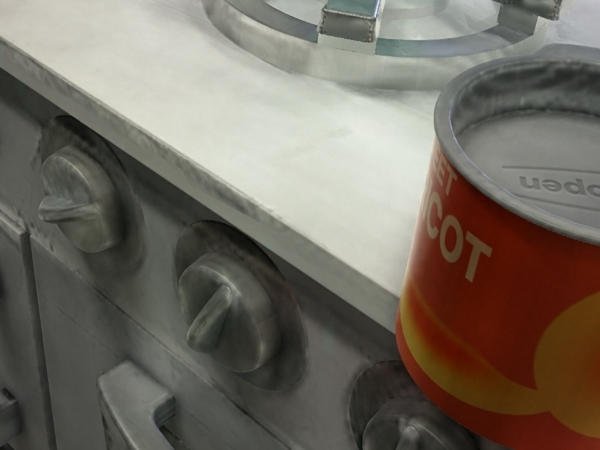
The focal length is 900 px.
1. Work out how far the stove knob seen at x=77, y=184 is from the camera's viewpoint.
300 mm.
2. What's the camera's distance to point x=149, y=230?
298 mm.
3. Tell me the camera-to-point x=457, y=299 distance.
174 mm.
